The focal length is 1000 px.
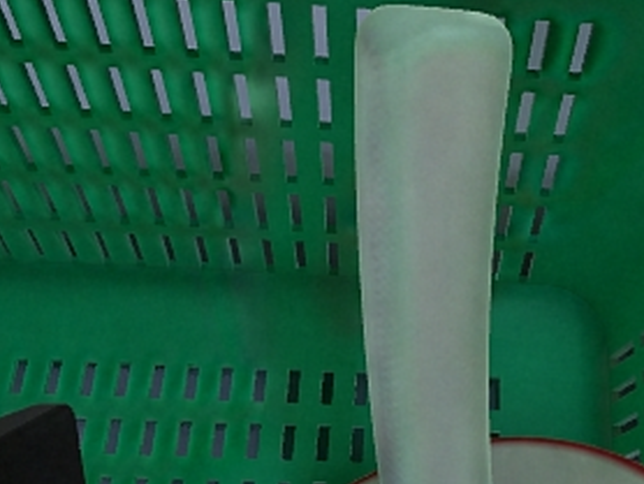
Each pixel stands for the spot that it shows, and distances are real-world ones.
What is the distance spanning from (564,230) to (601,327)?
0.03 m

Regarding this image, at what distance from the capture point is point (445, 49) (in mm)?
125

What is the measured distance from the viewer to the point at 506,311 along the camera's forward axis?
225mm

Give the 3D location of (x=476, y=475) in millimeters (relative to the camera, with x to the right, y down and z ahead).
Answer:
(22, 34, 145)

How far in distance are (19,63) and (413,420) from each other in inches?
3.59

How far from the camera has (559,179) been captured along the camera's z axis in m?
0.19

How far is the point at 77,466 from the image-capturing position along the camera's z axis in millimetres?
83

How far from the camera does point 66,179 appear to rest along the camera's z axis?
0.668 ft

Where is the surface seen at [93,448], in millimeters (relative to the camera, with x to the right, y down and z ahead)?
(-47, 42, 220)

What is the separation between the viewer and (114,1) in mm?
160

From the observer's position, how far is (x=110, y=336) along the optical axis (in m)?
0.23

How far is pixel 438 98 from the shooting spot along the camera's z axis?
12.7 centimetres

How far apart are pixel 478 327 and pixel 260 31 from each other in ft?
0.20

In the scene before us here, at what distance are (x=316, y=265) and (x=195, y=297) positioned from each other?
0.03 m

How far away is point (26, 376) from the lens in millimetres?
227

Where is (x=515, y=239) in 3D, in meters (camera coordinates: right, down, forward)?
(0.041, 0.000, 0.209)
